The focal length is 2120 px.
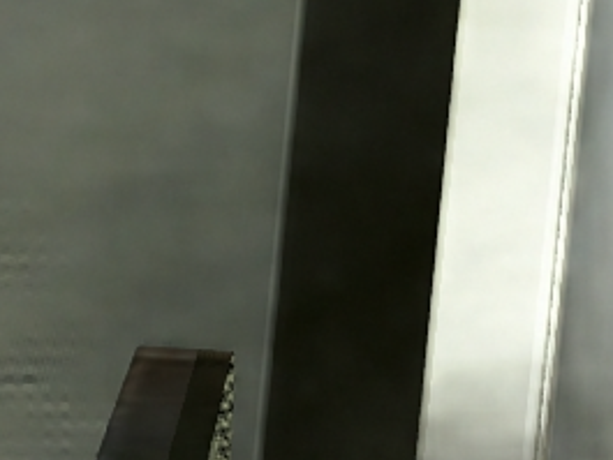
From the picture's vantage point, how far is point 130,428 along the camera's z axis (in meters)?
0.140

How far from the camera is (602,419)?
18.7cm

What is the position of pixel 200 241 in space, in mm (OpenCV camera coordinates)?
(-15, 2, 308)

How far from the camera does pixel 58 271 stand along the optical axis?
314 mm

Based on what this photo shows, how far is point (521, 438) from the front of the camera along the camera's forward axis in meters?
0.160

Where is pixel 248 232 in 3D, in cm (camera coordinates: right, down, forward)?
(-0.8, 0.0, 30.6)

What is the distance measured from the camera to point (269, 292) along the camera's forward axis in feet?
1.001

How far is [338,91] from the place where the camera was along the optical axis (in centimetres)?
32.4

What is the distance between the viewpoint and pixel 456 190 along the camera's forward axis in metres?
0.161

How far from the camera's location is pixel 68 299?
0.314m

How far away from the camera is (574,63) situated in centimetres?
15.8

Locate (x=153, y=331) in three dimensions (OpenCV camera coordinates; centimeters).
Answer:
(-2.2, 1.5, 31.0)

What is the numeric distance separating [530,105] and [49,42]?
16.5 centimetres

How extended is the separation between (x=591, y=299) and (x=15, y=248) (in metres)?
0.158
